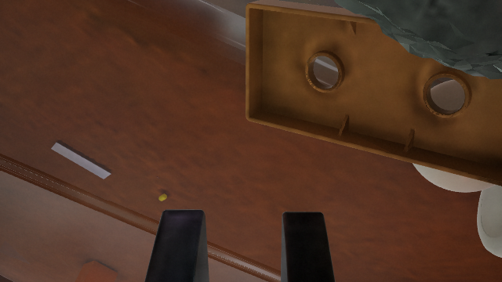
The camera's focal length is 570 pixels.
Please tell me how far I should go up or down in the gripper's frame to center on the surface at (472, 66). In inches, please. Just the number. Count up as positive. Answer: 1.2
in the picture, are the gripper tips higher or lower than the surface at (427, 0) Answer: lower
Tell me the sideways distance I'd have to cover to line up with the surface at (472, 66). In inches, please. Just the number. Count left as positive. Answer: -1.6
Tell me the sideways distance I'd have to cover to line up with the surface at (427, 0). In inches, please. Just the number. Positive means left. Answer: -1.2
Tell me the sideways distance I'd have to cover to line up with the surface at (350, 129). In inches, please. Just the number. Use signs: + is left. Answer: -1.3
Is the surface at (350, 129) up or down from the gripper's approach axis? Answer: down
